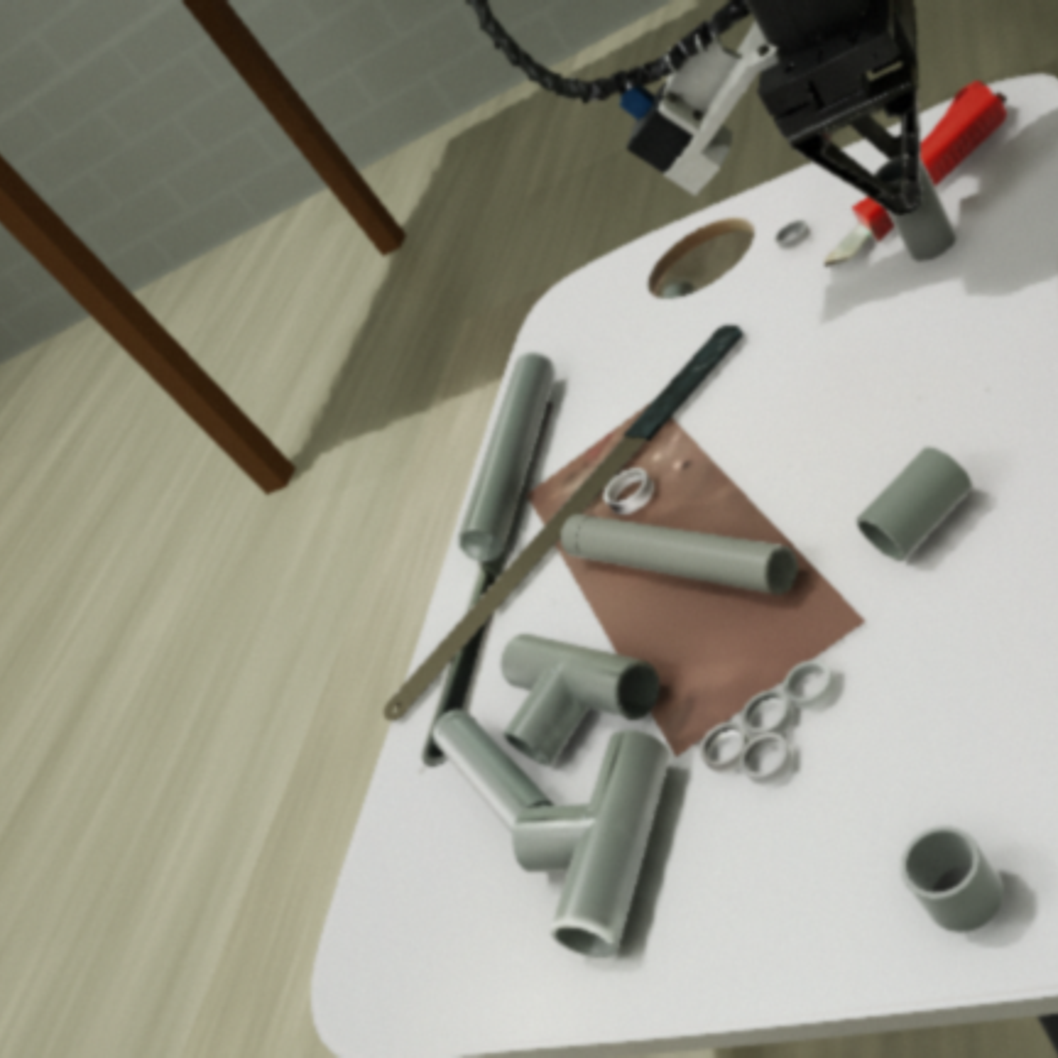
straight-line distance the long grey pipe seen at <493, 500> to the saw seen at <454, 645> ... 88 millimetres
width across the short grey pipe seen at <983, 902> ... 25 millimetres
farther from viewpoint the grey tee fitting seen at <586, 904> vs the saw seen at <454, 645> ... the saw
